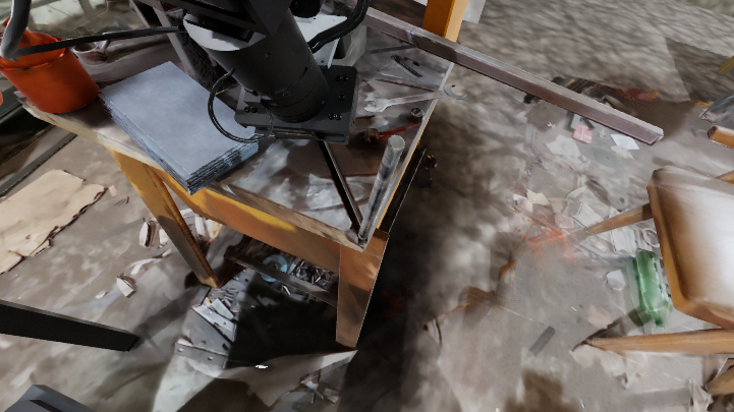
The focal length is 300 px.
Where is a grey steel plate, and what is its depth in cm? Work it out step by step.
Pixel: (184, 102)
Edge pixels: (150, 138), (200, 84)
Apparent size = √((200 - 150)² + (138 - 84)²) = 74 px
Actual size ≈ 10.3 cm
Distance from the camera = focal length × actual size / apparent size = 300 × 10.3 / 74 = 41.8 cm
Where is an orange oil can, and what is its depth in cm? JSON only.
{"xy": [55, 84], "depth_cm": 38.4}
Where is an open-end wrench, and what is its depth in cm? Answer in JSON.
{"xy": [381, 105], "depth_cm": 50.1}
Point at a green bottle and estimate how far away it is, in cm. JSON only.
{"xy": [644, 263], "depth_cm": 123.9}
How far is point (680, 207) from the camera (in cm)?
90.9
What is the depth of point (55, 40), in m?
0.38
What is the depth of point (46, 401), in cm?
23.6
